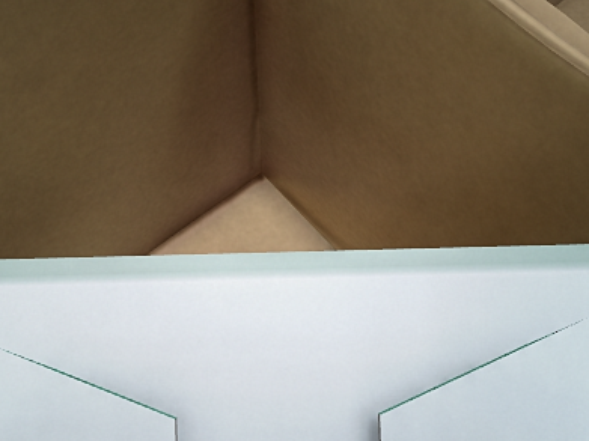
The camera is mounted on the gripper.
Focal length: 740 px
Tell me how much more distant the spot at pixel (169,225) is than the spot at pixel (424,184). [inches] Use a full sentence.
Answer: From the camera, the spot at pixel (169,225) is more distant than the spot at pixel (424,184) by 5.5 inches.
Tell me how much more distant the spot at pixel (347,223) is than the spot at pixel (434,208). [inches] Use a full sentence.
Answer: From the camera, the spot at pixel (347,223) is more distant than the spot at pixel (434,208) by 4.0 inches.
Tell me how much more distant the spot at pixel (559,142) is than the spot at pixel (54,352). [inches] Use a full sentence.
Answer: From the camera, the spot at pixel (559,142) is more distant than the spot at pixel (54,352) by 9.3 inches.
